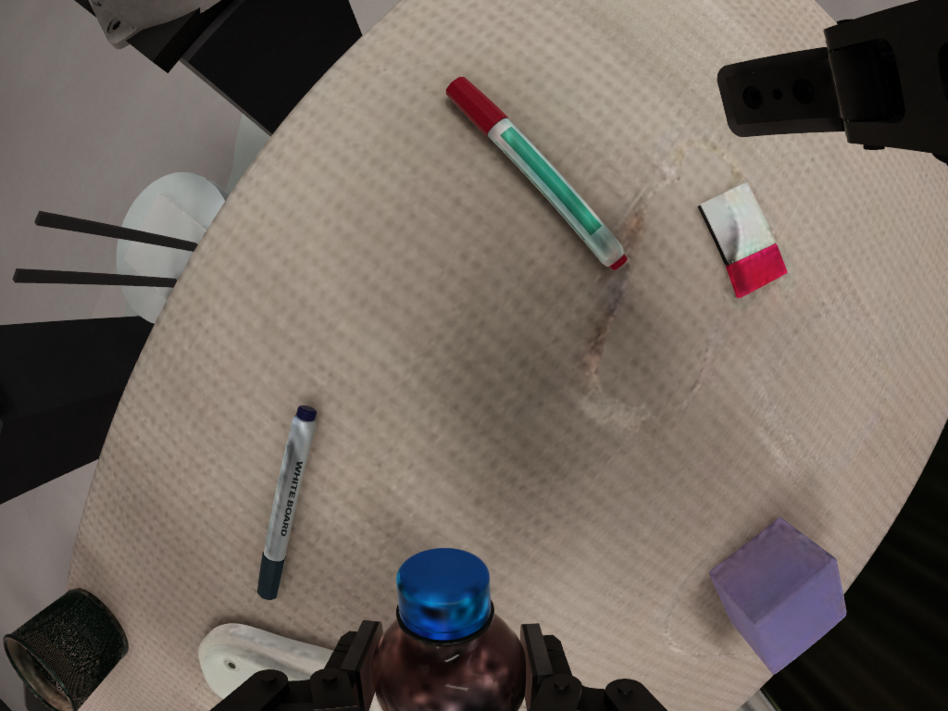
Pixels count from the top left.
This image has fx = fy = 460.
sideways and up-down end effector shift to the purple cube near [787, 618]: Right: 20.5 cm and down: 5.1 cm
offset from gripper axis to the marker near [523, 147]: Right: 3.6 cm and up: 22.8 cm
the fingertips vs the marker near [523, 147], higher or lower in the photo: Lower
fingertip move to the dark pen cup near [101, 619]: Left: 32.1 cm, down: 11.7 cm and forward: 11.7 cm
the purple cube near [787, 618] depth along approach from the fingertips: 5.9 cm
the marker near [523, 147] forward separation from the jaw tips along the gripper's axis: 6.8 cm
